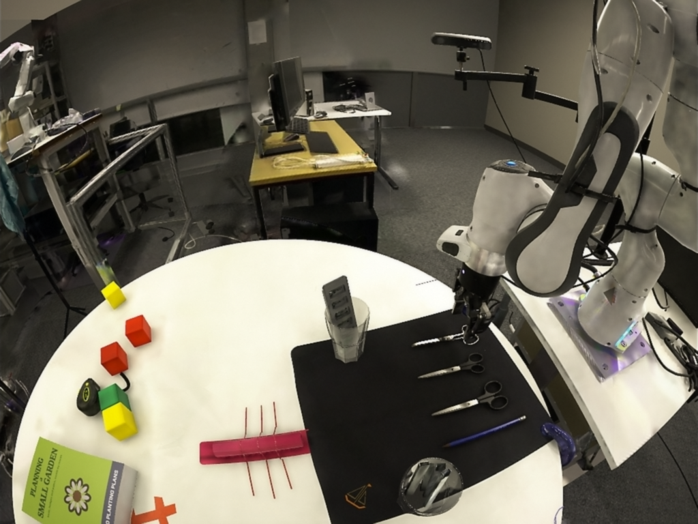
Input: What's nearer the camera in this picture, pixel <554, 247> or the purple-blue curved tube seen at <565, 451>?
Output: pixel <554, 247>
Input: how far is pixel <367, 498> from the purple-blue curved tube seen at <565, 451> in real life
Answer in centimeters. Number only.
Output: 36.6
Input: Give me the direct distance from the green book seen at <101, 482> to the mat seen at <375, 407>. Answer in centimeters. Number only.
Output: 51.6
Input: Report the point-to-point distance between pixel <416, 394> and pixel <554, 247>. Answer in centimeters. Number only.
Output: 35.9
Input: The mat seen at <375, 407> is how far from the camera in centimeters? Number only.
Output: 49.7
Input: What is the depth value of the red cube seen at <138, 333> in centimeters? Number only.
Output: 56.9
